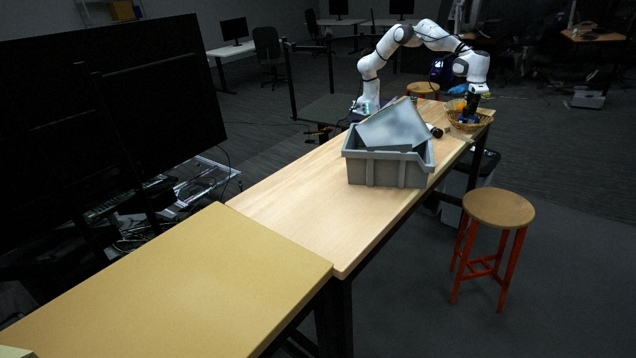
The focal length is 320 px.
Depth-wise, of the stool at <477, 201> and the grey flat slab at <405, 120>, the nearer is the grey flat slab.
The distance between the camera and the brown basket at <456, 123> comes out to 5.3 ft.
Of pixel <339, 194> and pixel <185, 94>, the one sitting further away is pixel <185, 94>.
